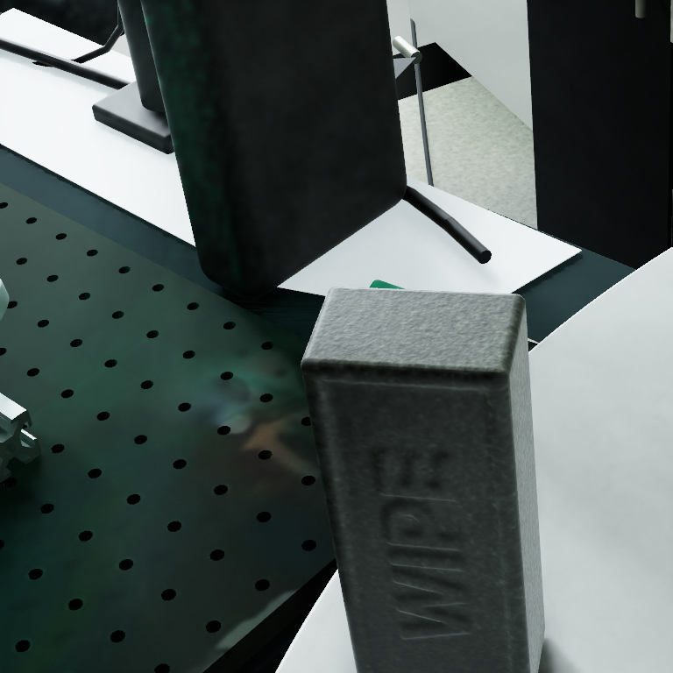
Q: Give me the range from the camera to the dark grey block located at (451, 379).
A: It's 35.2 centimeters away.
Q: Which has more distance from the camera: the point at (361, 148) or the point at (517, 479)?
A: The point at (361, 148) is further away.
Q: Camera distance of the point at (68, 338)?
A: The depth is 71.4 centimeters.
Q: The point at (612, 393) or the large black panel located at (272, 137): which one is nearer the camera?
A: The point at (612, 393), I think.
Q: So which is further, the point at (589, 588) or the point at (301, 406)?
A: The point at (301, 406), by depth.
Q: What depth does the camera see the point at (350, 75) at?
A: Estimated at 71.3 centimeters.
